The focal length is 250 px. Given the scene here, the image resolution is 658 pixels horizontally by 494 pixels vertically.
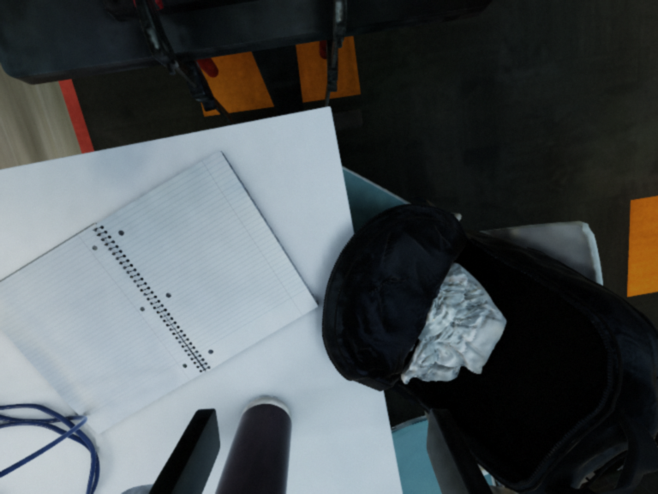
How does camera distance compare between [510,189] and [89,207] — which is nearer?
[89,207]

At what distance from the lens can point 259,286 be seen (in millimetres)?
382

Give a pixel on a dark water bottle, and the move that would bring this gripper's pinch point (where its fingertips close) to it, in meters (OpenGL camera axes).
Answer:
(253, 438), offset (-0.100, -0.189, -0.225)

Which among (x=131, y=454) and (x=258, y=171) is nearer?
(x=258, y=171)

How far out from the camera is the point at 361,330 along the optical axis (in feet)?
1.166

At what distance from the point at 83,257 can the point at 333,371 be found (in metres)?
0.412

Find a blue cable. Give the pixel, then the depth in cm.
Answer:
[11,420], 39.1 cm

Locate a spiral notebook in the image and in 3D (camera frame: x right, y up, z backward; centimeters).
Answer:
[85,315], at (-36.1, -10.1, -37.4)

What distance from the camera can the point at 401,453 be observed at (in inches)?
30.85

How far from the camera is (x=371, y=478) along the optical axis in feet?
1.516

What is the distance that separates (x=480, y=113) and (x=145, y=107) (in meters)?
1.352

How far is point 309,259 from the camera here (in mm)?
387

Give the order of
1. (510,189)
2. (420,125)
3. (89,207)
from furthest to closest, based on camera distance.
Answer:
(510,189) → (420,125) → (89,207)

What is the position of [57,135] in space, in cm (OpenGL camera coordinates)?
(-104.3, 42.7, -97.2)

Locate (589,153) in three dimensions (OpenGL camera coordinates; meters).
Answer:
(1.160, 0.415, -1.127)

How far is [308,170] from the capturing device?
0.366 metres

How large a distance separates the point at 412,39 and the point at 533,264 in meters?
1.058

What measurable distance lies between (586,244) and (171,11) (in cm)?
62.2

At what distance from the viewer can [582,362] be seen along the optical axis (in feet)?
1.021

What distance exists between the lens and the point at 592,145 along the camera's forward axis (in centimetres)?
112.1
